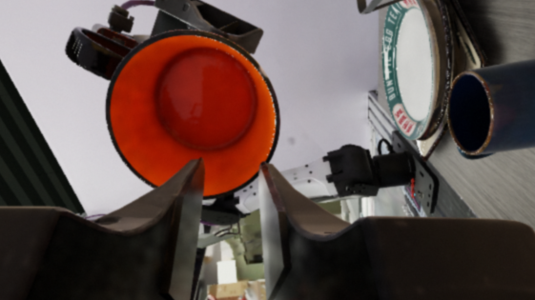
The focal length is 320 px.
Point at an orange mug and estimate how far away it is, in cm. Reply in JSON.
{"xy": [204, 94], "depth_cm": 23.9}
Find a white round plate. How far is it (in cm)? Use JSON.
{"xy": [407, 66], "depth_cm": 48.4}
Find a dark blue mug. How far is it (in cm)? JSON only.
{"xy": [479, 121], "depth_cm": 27.1}
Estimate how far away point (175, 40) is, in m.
0.165
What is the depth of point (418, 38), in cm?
43.1
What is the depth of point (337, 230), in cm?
7.3
